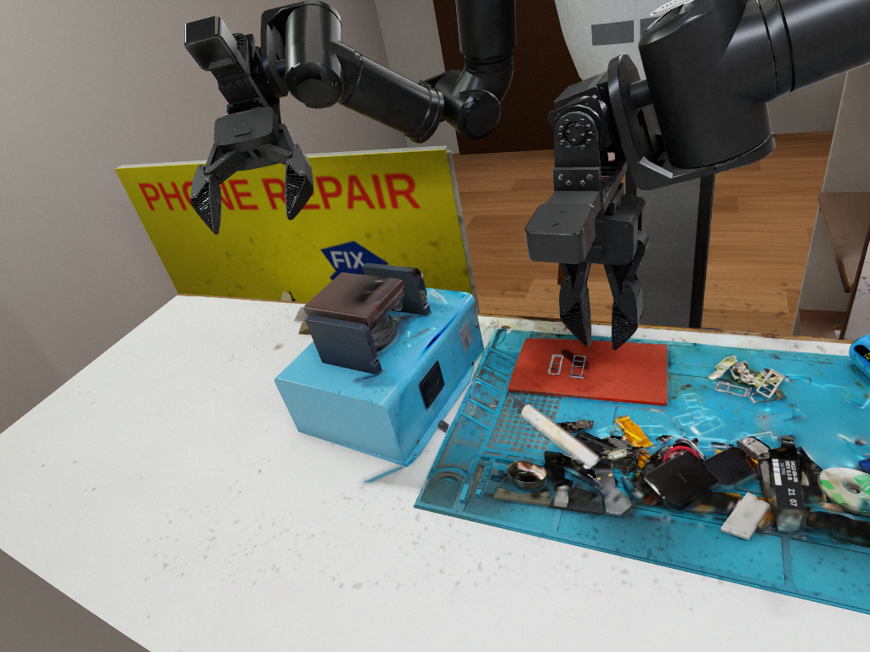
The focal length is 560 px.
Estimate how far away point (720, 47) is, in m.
0.389
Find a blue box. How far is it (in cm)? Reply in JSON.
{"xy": [388, 382], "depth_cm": 58.7}
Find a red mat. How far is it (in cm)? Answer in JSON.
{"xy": [630, 379], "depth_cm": 63.9}
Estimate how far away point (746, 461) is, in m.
0.521
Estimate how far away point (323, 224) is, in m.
1.282
